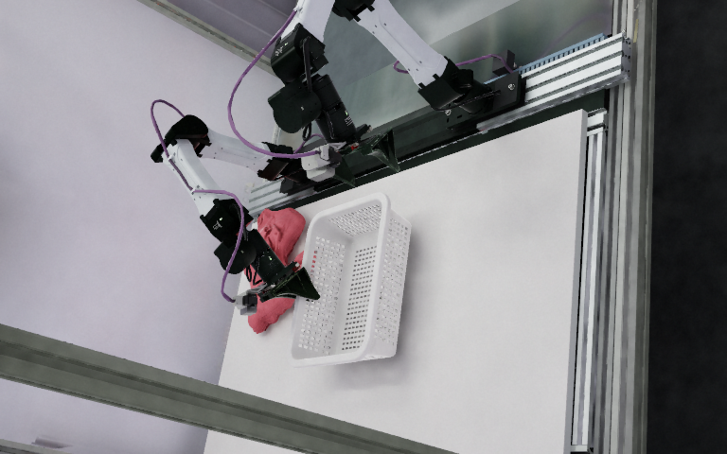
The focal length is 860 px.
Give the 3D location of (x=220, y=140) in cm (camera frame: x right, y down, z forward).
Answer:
(-33.6, -20.3, 200.7)

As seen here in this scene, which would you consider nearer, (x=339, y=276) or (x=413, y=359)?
(x=413, y=359)

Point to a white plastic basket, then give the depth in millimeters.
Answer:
(365,352), 1638 millimeters

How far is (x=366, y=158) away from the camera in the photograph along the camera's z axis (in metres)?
2.073

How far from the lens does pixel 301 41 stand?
1406 millimetres

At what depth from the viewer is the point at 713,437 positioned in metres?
1.970

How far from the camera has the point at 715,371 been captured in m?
2.023

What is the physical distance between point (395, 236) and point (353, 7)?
469mm

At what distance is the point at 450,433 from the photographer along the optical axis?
155.0 centimetres

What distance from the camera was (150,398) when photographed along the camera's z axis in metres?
0.813

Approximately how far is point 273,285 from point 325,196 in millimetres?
447

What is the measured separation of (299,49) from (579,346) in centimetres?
67.4

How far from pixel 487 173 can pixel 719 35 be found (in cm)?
105.2

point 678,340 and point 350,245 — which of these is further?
point 678,340

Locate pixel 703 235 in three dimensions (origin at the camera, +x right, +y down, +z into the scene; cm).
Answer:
(86.2, 2.0, 217.4)

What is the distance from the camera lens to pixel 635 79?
1.570m

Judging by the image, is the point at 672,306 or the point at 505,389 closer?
the point at 505,389

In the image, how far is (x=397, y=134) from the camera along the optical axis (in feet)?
6.590
